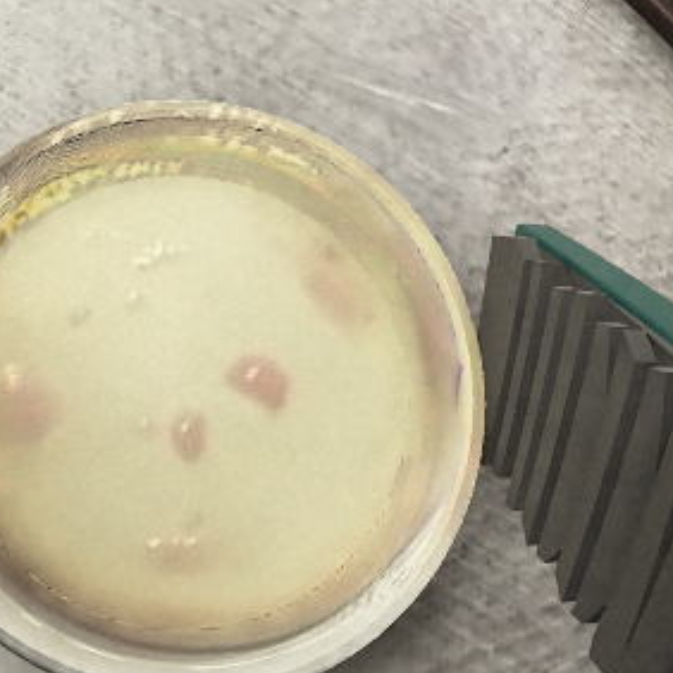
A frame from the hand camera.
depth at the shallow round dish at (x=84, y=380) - 0.081 meters
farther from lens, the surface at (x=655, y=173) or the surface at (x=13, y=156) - the surface at (x=655, y=173)
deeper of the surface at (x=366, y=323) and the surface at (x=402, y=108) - the surface at (x=402, y=108)
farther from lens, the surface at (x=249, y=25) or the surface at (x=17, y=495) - the surface at (x=249, y=25)
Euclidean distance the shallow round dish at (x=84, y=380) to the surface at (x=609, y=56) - 0.112 meters
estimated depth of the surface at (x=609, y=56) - 0.137 meters
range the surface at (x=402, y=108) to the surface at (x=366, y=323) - 0.050 meters
